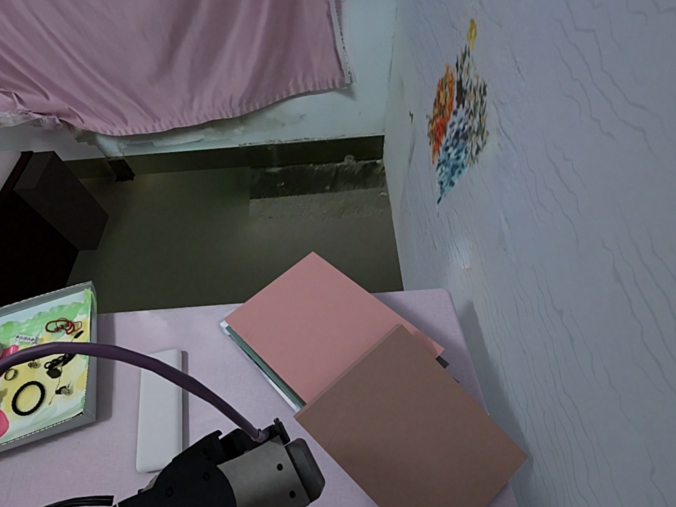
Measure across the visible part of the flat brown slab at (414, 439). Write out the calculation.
True size ≈ 18.7 cm
Opposite edges: (362, 489), (465, 391)
Apparent size = √((465 − 362)² + (489 − 391)²) = 142 px
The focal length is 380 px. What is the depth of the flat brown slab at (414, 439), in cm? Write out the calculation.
Depth = focal length × true size / apparent size = 380 × 18.7 / 142 = 50.0 cm
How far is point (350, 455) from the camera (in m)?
0.479
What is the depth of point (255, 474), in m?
0.301
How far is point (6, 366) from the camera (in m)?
0.205
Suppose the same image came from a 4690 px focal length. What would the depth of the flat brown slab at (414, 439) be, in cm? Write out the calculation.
Depth = focal length × true size / apparent size = 4690 × 18.7 / 142 = 617.6 cm
